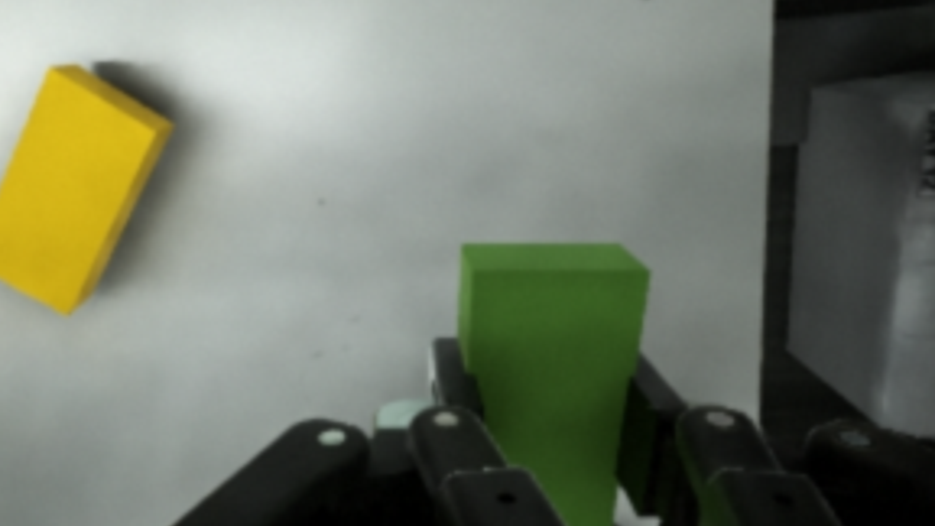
Input: Depth of the yellow building block toy @ (x=53, y=176) from the viewer?
Output: The yellow building block toy @ (x=53, y=176) sits about 220mm away.
Input: From end to end, how long is the yellow building block toy @ (x=53, y=176)?
Output: It measures roughly 66mm.
